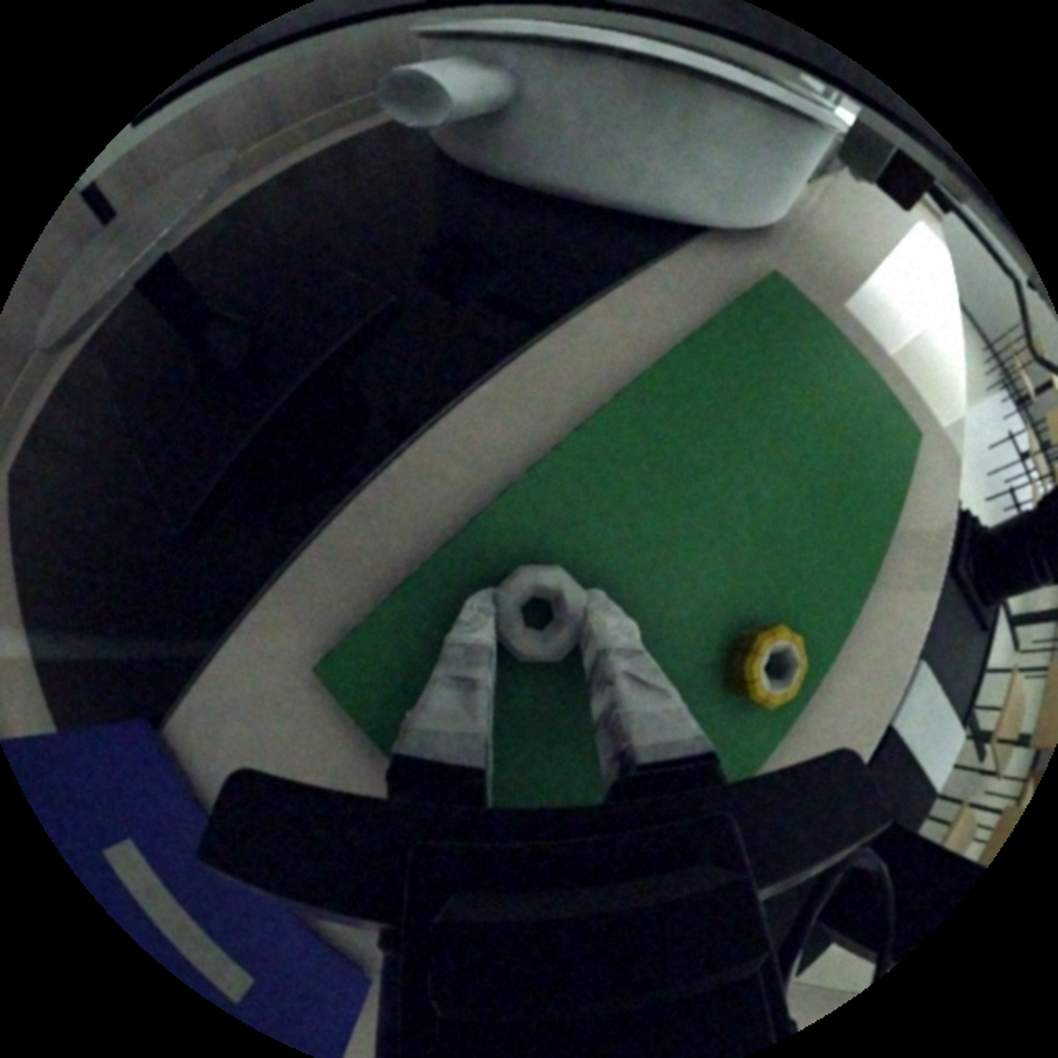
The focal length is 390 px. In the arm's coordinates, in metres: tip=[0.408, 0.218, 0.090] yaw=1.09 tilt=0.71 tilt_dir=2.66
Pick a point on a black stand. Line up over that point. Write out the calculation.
Black stand: pixel (227, 352)
Spot straight below the gripper: (536, 600)
Offset right in the picture ≈ -0.146 m
Offset up in the picture ≈ 0.102 m
Picture right, in the arm's axes = (cos(yaw), sin(yaw)) = (cos(1.09), sin(1.09)) = (0.462, 0.887)
Picture up, in the arm's axes = (-sin(yaw), cos(yaw)) = (-0.887, 0.462)
Move = offset right * picture right + offset up * picture up = -0.146 * (0.462, 0.887) + 0.102 * (-0.887, 0.462) = (-0.158, -0.082) m
New position = tip + move = (0.408, 0.218) + (-0.158, -0.082) = (0.250, 0.136) m
Distance to move = sqrt((-0.158)^2 + (-0.082)^2) = 0.178 m
Lined up already (within 0.02 m)? 0.178 >= 0.02, so no
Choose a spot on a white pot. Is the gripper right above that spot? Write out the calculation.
White pot: pixel (468, 96)
Spot straight below the gripper: (536, 600)
Offset right in the picture ≈ -0.038 m
Offset up in the picture ≈ 0.218 m
Picture right, in the arm's axes = (cos(yaw), sin(yaw)) = (cos(1.09), sin(1.09)) = (0.462, 0.887)
Picture up, in the arm's axes = (-sin(yaw), cos(yaw)) = (-0.887, 0.462)
Move = offset right * picture right + offset up * picture up = -0.038 * (0.462, 0.887) + 0.218 * (-0.887, 0.462) = (-0.211, 0.067) m
New position = tip + move = (0.408, 0.218) + (-0.211, 0.067) = (0.197, 0.285) m
Distance to move = sqrt((-0.211)^2 + 0.067^2) = 0.221 m
Lined up (within 0.02 m)? 0.221 >= 0.02, so no
